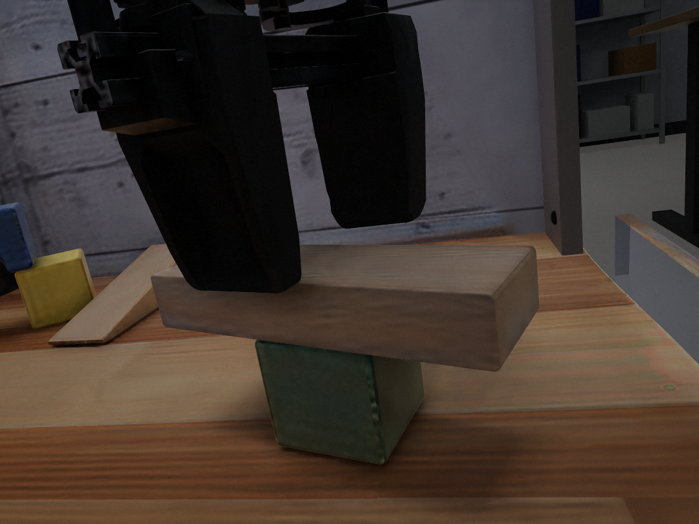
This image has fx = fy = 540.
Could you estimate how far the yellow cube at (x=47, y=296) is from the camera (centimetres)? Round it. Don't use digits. twenty-five centimetres
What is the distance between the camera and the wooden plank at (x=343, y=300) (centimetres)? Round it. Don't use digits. eleven centimetres
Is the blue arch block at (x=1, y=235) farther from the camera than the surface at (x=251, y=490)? yes
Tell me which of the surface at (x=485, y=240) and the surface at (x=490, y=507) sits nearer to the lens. the surface at (x=490, y=507)
